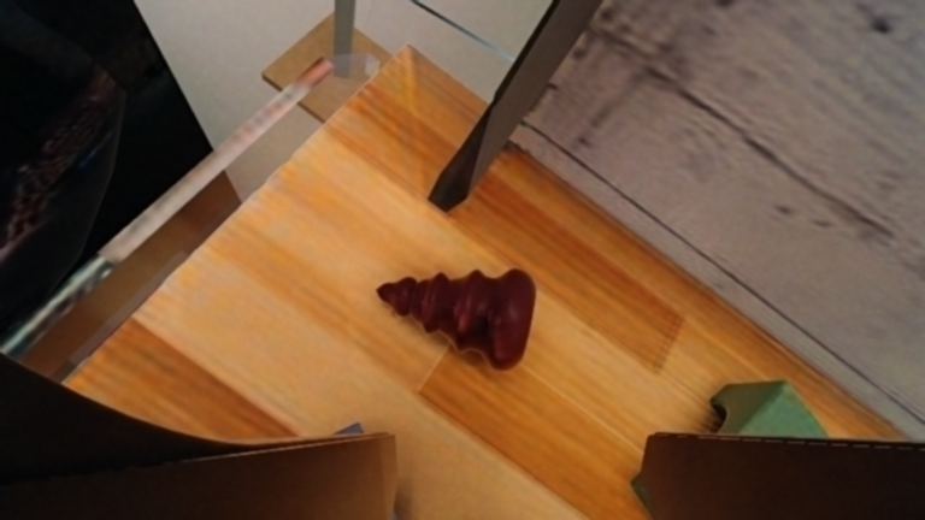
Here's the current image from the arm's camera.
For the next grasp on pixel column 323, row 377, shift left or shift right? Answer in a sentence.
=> In this image, pixel column 323, row 377 sits on the gripper's left.
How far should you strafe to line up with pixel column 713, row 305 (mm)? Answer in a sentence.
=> The side offset from the fingertips to pixel column 713, row 305 works out to 96 mm to the right.
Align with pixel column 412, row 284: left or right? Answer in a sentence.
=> Aligning the TCP with pixel column 412, row 284 requires a shift to the left.
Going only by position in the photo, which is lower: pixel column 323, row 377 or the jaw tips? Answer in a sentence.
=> In the photo, the jaw tips appear lower than pixel column 323, row 377.
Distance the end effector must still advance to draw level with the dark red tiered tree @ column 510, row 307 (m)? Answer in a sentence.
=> The fingertips would draw level with the dark red tiered tree @ column 510, row 307 after a forward move of 0.052 m.
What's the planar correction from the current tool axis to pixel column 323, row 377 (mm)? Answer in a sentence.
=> To center pixel column 323, row 377 on the tool axis, the gripper moves 57 mm to the left and 22 mm down.
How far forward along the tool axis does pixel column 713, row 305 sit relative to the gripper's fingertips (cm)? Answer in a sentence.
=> The along-axis distance from the fingertips to pixel column 713, row 305 works out to 10.6 cm.
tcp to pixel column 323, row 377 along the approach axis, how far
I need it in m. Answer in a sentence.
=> Counting only the direction the gripper points, pixel column 323, row 377 is ahead of the jaw tips by 0.054 m.
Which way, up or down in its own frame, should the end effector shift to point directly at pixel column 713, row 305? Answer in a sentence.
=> To aim directly at pixel column 713, row 305, the end effector must shift, in its own frame, down.
